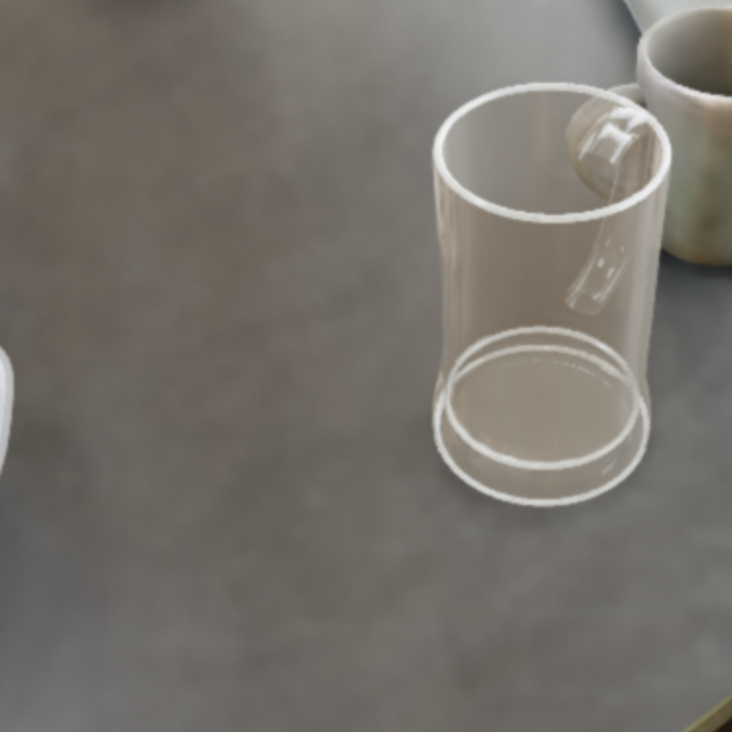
Judging by the image, how wide do you think the clear glass mug at pixel (525, 241) is? Use cm. Tell me briefly.

The real width of the clear glass mug at pixel (525, 241) is roughly 8.3 centimetres.

Looking at this photo, what's the depth of the clear glass mug at pixel (525, 241)? Use cm. Tell me briefly.

In camera coordinates, the clear glass mug at pixel (525, 241) has a depth of 43.3 centimetres.

How long is the clear glass mug at pixel (525, 241) please? Use cm. Tell me briefly.

Measured along its longest side, the clear glass mug at pixel (525, 241) is about 17.4 centimetres.

